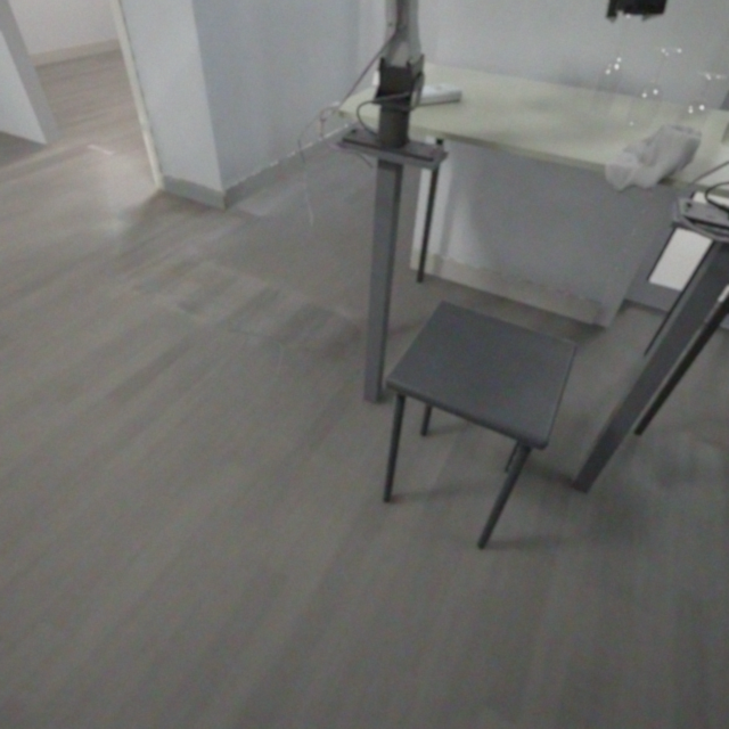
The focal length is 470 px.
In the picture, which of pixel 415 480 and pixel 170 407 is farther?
pixel 170 407

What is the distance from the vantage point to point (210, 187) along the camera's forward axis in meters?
2.280

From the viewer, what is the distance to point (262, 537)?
1.120m

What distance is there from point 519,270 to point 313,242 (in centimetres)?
90.1

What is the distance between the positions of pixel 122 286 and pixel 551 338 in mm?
1582

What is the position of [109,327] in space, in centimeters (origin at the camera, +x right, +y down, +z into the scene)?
(-88.4, -12.9, 164.5)

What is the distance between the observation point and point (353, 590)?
1040mm

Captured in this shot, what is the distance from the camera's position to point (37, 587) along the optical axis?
1.019m

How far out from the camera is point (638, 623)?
1014 millimetres

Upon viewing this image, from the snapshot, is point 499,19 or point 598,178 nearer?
point 499,19

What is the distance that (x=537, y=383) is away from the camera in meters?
0.890

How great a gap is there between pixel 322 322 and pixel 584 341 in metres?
0.940

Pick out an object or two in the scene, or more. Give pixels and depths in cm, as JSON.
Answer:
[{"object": "tall clear wine glass", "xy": [608, 91], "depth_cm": 105.8}, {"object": "white rectangular box", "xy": [426, 99], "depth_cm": 114.2}, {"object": "white cloth", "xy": [652, 164], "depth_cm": 89.9}, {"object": "wide clear wine glass", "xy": [649, 98], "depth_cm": 103.3}]

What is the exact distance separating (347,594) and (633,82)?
1514 mm

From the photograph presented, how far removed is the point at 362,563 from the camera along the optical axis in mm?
1084

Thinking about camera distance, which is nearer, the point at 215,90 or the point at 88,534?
the point at 88,534

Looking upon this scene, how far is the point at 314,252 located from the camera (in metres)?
2.059

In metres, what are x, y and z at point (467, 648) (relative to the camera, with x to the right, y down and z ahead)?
(0.210, 0.579, 0.966)
